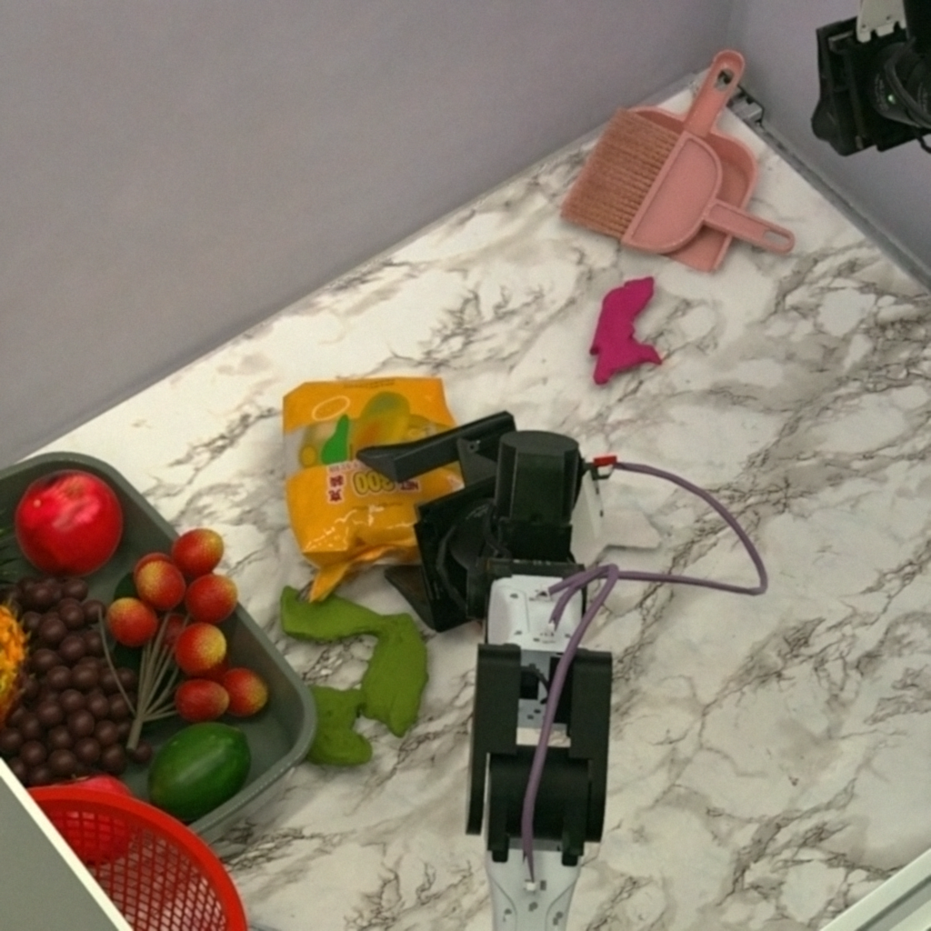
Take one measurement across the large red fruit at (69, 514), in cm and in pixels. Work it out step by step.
Actual span ≈ 8.4 cm
Edge pixels: (69, 470), (69, 579)
Apparent span = 579 - 470 = 109 px
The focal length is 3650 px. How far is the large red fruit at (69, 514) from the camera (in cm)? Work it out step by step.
Depth = focal length × actual span / apparent span = 3650 × 8.4 / 109 = 281.3 cm
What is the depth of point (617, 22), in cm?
309.5
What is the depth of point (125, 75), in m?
2.691
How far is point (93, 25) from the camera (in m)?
2.625
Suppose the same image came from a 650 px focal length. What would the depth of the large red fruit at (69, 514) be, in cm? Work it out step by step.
Depth = focal length × actual span / apparent span = 650 × 8.4 / 109 = 50.1 cm
